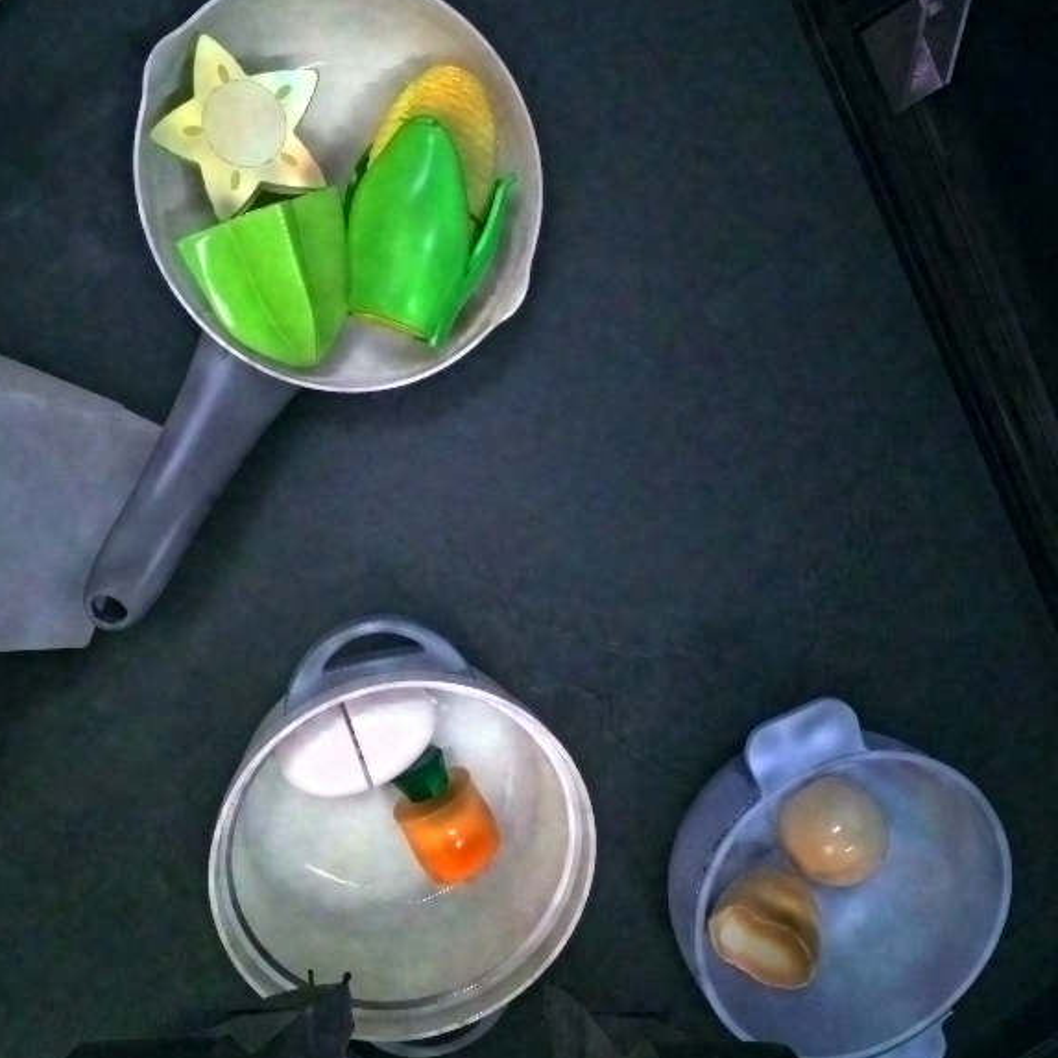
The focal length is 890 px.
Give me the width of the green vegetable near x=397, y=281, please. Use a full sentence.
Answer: Measured across, the green vegetable near x=397, y=281 comes to 3.4 centimetres.
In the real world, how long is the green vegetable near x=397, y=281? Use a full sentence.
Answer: Along its longest axis, the green vegetable near x=397, y=281 measures 5.3 centimetres.
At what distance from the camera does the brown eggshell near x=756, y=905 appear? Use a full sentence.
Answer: Along the camera's viewing axis, the brown eggshell near x=756, y=905 is 32.2 centimetres out.
